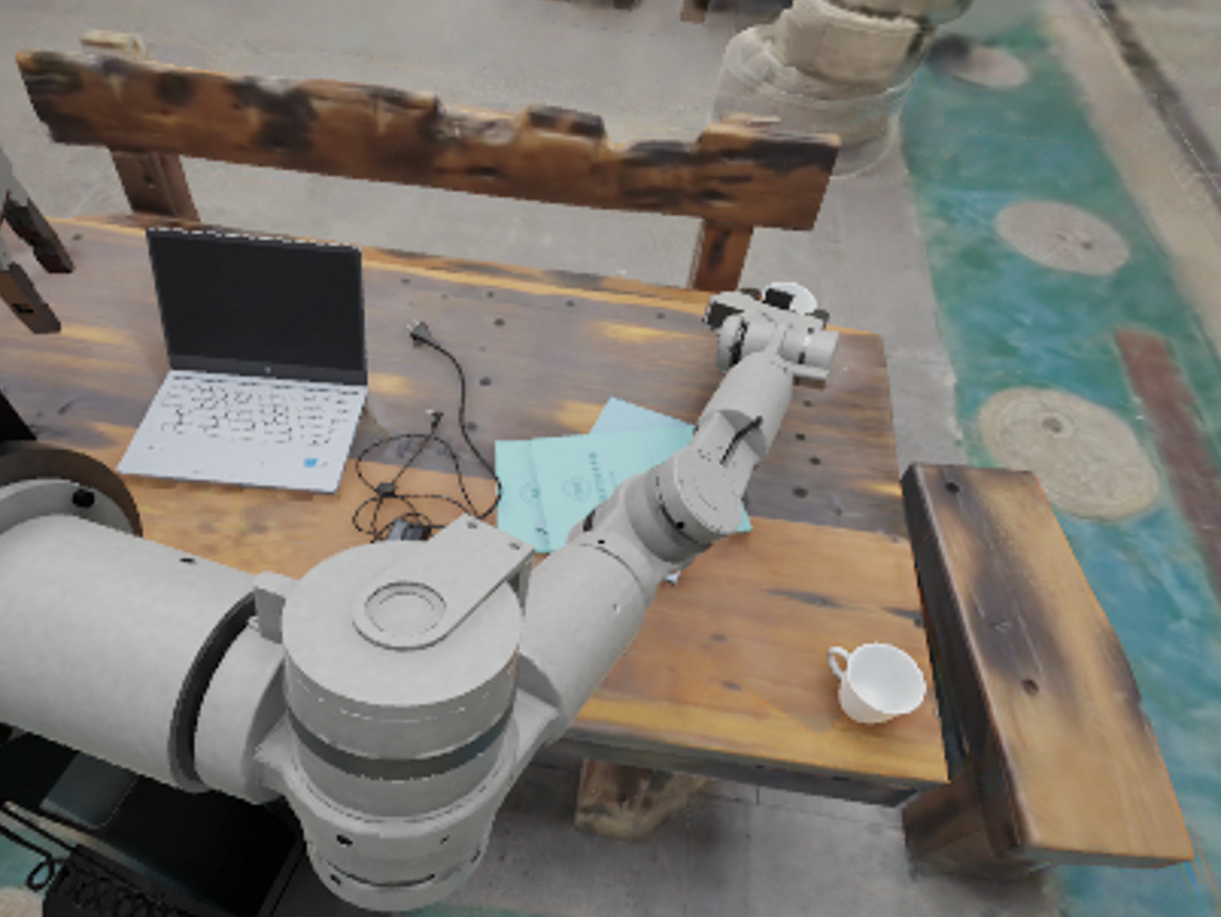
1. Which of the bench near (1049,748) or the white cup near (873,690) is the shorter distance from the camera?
the white cup
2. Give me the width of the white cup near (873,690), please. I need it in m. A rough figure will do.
roughly 0.10 m
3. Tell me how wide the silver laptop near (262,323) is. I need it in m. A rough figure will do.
roughly 0.32 m
